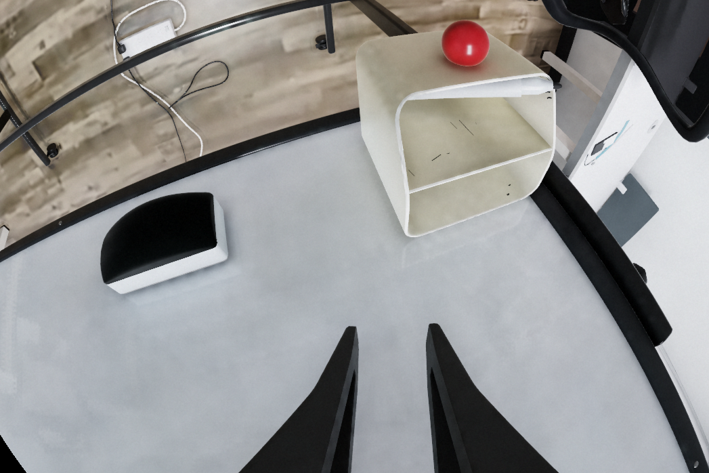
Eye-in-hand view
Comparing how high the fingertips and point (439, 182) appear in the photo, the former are lower.
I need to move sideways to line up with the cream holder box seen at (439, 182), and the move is 3.0 cm to the right.
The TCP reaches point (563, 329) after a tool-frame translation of 11.8 cm to the right, 7.2 cm down and 4.0 cm forward.
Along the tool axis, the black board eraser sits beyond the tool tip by 8.0 cm.
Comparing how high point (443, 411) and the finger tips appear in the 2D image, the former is lower.
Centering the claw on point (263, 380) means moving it 7.9 cm to the left and 8.3 cm down.
